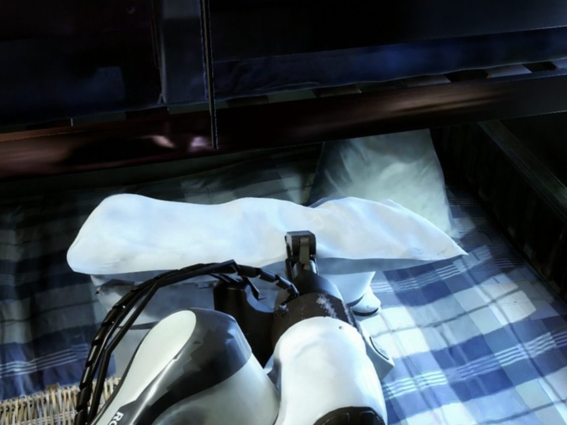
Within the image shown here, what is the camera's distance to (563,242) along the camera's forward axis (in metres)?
2.042

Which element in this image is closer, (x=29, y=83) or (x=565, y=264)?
(x=29, y=83)

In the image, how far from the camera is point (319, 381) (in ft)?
1.940

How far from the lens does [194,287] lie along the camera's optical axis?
1162 millimetres

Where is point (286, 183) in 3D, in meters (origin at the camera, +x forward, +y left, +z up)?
(2.306, -0.010, 0.091)

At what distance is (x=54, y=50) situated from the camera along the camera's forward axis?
108.3 centimetres

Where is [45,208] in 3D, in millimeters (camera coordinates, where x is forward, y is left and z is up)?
(2241, 733, 11)

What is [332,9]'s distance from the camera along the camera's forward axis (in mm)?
1128

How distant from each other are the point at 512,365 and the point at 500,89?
797mm

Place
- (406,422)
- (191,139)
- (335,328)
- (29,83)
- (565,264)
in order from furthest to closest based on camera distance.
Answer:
(565,264), (406,422), (191,139), (29,83), (335,328)

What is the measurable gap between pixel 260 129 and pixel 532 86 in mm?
494

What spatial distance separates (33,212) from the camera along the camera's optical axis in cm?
222.5

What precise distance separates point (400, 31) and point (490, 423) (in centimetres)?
93.7

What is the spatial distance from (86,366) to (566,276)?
5.635 ft

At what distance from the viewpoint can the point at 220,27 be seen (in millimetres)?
1097

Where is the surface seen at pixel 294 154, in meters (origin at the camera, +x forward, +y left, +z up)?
(2.490, -0.038, 0.198)

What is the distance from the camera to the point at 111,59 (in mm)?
1107

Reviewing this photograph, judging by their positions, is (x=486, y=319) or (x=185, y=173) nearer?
(x=486, y=319)

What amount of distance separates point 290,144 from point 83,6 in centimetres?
39.9

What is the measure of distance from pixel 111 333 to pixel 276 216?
372 mm

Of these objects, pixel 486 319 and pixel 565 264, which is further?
pixel 565 264

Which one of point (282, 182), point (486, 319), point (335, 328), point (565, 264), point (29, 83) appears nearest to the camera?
point (335, 328)

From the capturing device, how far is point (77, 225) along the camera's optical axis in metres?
2.140
